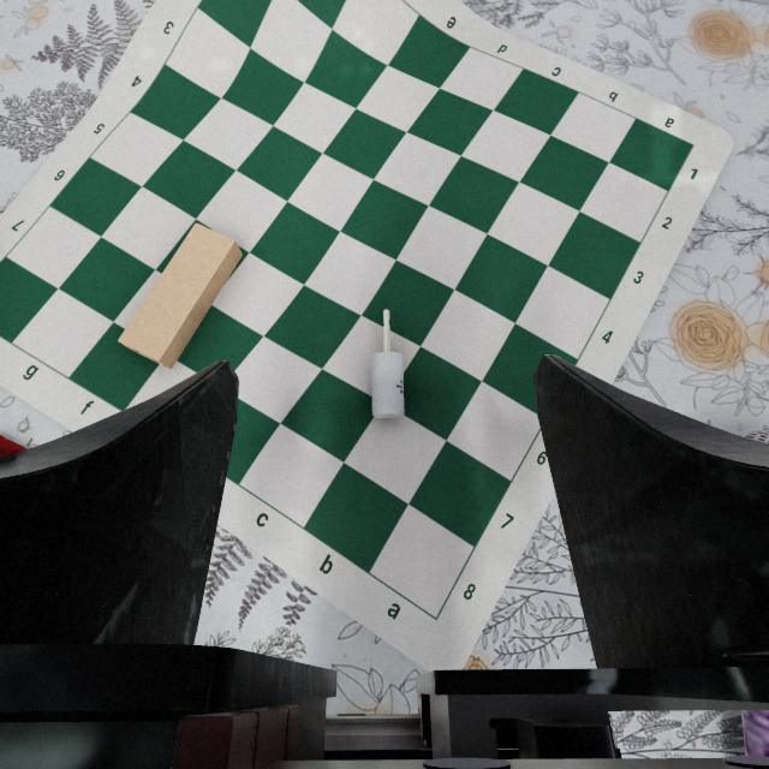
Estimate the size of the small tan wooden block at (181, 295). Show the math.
True size ~ 7.5 cm
Edge pixels: (144, 355), (220, 234)
Size in pixels = sqrt((220 - 144)**2 + (355 - 234)**2) = 143 px
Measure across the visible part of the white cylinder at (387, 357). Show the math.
True size ~ 5.6 cm
Edge pixels: (387, 310), (387, 417)
Size in pixels = 417 - 310 = 107 px
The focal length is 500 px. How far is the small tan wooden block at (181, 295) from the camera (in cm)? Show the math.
Depth = focal length * true size / size in pixels = 500 * 7.5 / 143 = 26.2 cm
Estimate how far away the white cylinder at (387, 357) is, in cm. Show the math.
Depth = focal length * true size / size in pixels = 500 * 5.6 / 107 = 26.2 cm
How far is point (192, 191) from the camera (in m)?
0.29
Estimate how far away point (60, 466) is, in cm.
7.3
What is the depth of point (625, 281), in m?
0.27
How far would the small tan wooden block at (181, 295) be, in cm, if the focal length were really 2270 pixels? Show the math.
Depth = focal length * true size / size in pixels = 2270 * 7.5 / 143 = 119.1 cm
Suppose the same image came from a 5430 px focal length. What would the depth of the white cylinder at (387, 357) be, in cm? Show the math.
Depth = focal length * true size / size in pixels = 5430 * 5.6 / 107 = 284.2 cm
